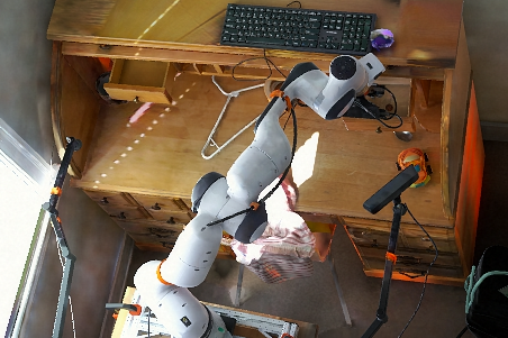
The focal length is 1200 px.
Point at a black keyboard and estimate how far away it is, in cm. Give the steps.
Position in the image: (275, 26)
Opposite edges: (225, 20), (370, 32)
Apparent size = √((370 - 225)² + (32 - 20)²) = 145 px
Physical size ≈ 43.6 cm
Distance = focal length × physical size / apparent size = 1200 × 43.6 / 145 = 360.8 cm
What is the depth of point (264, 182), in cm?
305.8
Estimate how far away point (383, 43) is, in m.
3.375
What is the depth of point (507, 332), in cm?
398.3
